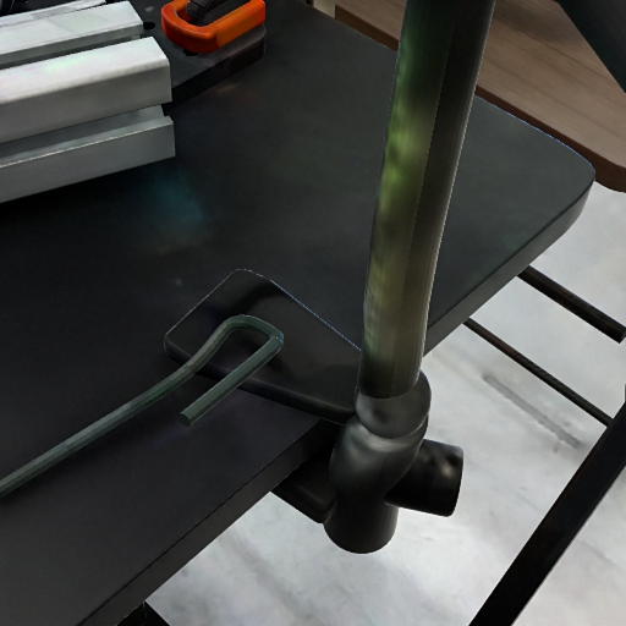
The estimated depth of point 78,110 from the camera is 30.6 cm.
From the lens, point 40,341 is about 29.5 cm away.
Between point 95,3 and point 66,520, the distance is 17.7 cm.
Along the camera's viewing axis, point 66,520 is 25.6 cm out.
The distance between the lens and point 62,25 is 31.9 cm.
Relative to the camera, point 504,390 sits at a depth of 127.1 cm.
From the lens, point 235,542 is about 110.3 cm away.
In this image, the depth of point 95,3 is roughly 32.9 cm.
